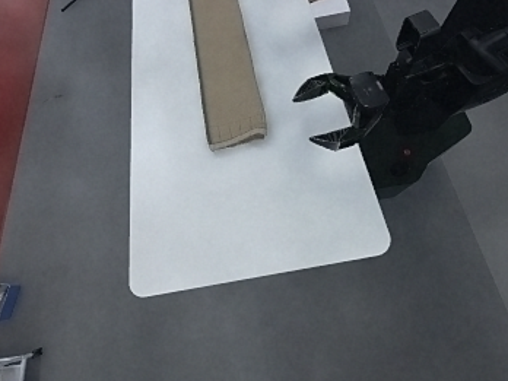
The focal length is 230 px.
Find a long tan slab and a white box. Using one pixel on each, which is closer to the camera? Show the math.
Long tan slab: at (238, 92), depth: about 64.9 cm
White box: at (330, 10), depth: about 162.9 cm
Compare the depths: 64.9 < 162.9
Answer: long tan slab
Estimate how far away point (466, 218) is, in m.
1.213
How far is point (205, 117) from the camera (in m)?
0.635
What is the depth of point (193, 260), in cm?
53.3
